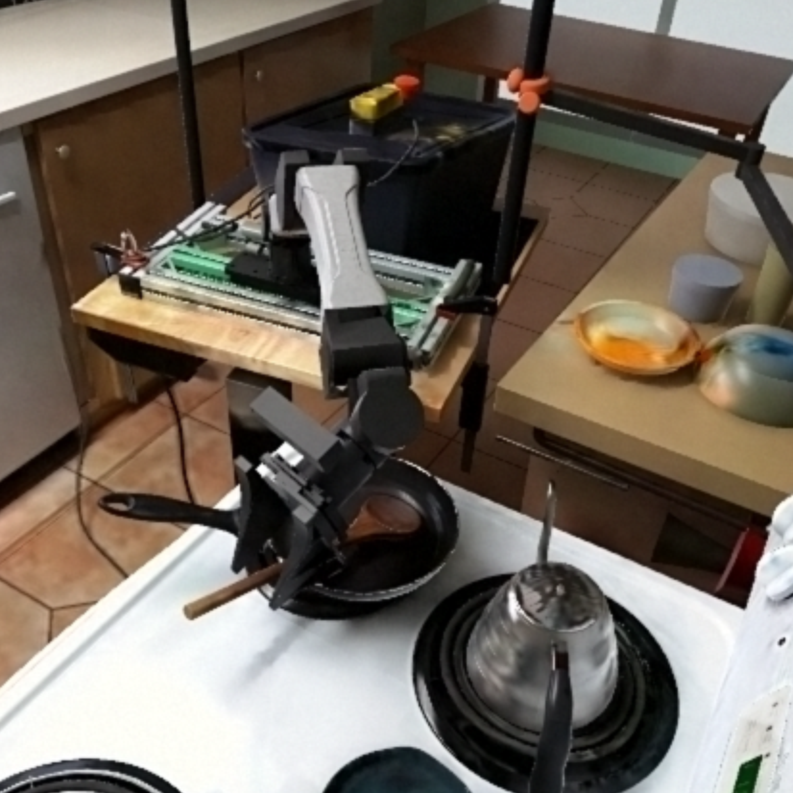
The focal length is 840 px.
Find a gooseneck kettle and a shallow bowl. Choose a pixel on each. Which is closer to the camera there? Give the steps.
Gooseneck kettle: pixel (542, 697), depth ≈ 70.5 cm
Shallow bowl: pixel (609, 335), depth ≈ 125.3 cm
Compare the depths: 70.5 < 125.3
Closer: gooseneck kettle
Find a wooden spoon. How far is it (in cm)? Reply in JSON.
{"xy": [388, 517], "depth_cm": 90.6}
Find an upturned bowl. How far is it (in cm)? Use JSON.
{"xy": [763, 371], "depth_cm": 110.0}
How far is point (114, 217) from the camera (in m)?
2.104
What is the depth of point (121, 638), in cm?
79.2
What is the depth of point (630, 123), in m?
1.222
